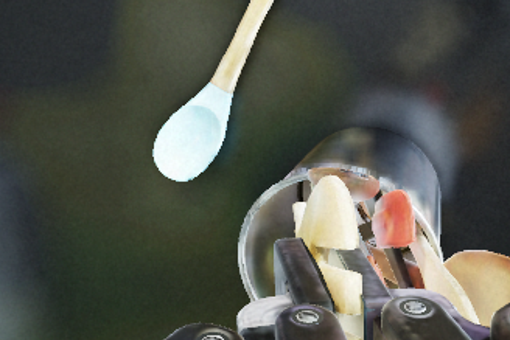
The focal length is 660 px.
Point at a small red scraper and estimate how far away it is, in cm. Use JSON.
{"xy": [391, 233], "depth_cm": 41.5}
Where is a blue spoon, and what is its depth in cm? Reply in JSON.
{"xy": [185, 148], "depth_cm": 64.0}
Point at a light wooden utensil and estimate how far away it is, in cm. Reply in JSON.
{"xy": [321, 215], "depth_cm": 15.7}
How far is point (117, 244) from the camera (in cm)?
72.0
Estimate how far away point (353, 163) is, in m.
0.47
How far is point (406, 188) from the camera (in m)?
0.47
